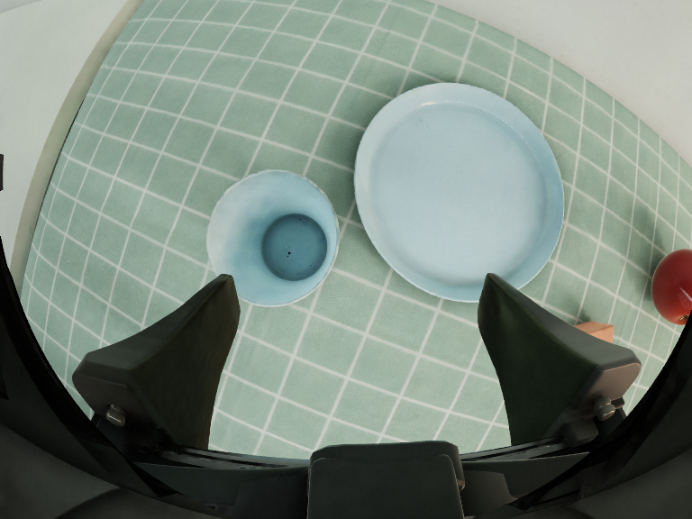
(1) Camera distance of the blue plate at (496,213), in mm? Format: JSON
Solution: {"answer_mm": 246}
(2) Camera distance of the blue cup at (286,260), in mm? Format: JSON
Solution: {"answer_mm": 248}
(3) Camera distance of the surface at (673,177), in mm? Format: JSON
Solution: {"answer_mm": 250}
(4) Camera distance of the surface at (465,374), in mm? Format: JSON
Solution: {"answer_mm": 246}
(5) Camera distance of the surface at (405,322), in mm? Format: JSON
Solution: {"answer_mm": 249}
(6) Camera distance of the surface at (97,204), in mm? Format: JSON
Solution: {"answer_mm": 255}
